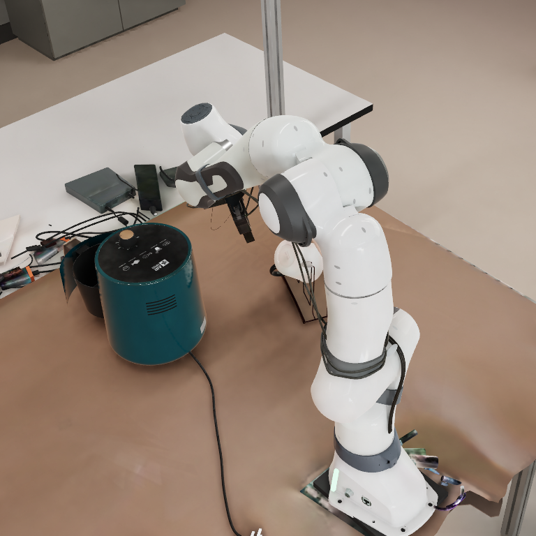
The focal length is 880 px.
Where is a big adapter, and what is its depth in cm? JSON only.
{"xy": [144, 177], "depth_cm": 255.7}
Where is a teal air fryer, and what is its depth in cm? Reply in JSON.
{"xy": [137, 289], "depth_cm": 186.2}
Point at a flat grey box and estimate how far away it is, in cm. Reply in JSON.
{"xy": [104, 186], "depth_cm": 255.1}
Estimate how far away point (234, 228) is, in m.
2.40
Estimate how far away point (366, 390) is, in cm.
145.2
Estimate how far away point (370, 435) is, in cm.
158.8
